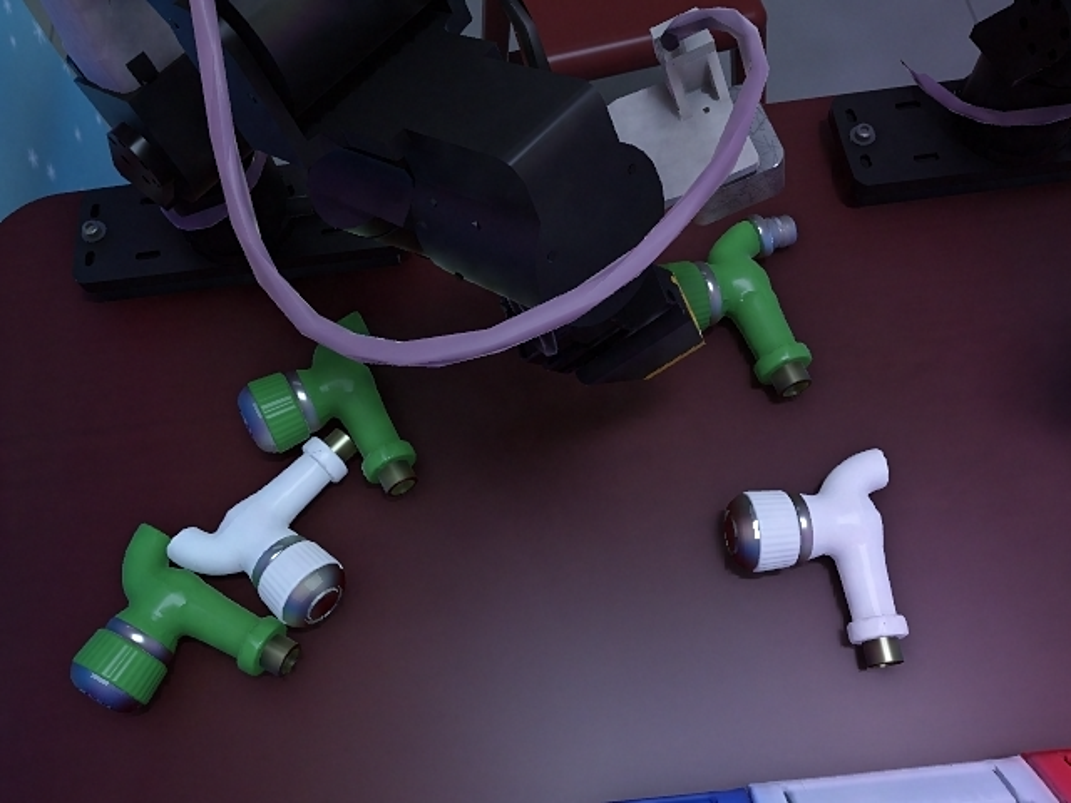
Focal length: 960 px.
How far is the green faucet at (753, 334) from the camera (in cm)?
54.7
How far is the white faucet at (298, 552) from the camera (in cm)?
50.1
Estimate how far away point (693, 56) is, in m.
0.360
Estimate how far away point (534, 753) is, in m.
0.456
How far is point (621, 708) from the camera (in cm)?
46.2
